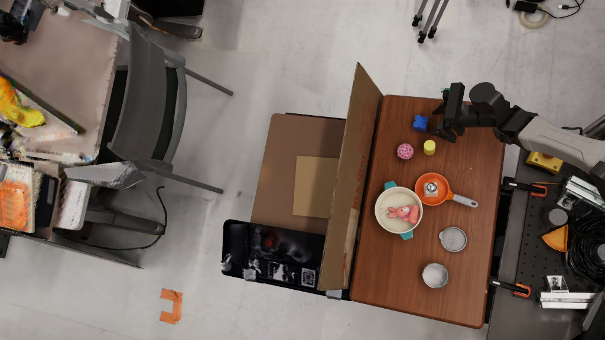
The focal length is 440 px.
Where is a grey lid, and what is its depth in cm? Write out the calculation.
Position in the image: (452, 234)
Opposite edges: (448, 227), (459, 251)
Apparent size = √((459 − 448)² + (251 − 227)²) = 26 px
Physical size ≈ 6.6 cm
Distance = focal length × physical size ÷ apparent size = 440 × 6.6 ÷ 26 = 111.7 cm
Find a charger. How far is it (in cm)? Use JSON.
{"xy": [527, 7], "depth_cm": 193.3}
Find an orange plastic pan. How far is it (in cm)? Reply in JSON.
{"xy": [441, 181], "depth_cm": 119.5}
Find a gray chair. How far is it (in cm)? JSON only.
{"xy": [139, 113], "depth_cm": 157.9}
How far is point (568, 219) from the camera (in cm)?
113.4
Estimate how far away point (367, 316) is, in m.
1.901
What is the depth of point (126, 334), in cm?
218.6
